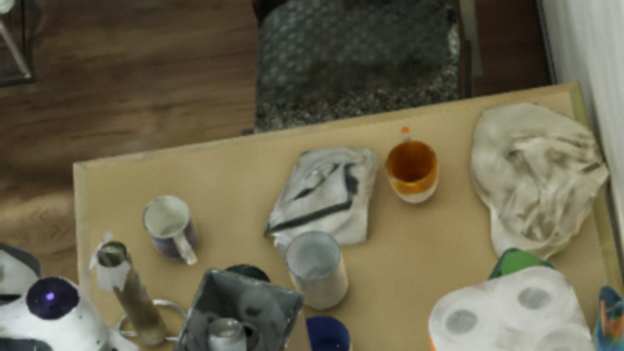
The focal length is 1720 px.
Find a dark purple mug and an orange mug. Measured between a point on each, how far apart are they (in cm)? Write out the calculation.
Dark purple mug: at (178, 232), depth ≈ 278.5 cm
Orange mug: at (412, 165), depth ≈ 288.7 cm
Difference in the image plane ≈ 39.4 cm
Depth difference = 288.7 − 278.5 = 10.2 cm
Straight-line distance = √(difference in the image plane² + depth difference²) = √(39.4² + 10.2²) = 40.7 cm
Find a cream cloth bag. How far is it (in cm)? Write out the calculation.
Pixel: (559, 188)
Edges: (479, 196), (602, 156)
Apparent span = √((602 − 479)² + (196 − 156)²) = 129 px
True span ≈ 22.2 cm
Depth = focal length × true span ÷ apparent span = 1720 × 22.2 ÷ 129 = 296.0 cm
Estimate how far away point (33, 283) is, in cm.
248.2
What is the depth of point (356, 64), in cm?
337.2
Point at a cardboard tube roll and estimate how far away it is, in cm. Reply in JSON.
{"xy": [136, 311], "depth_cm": 267.3}
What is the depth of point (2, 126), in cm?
392.6
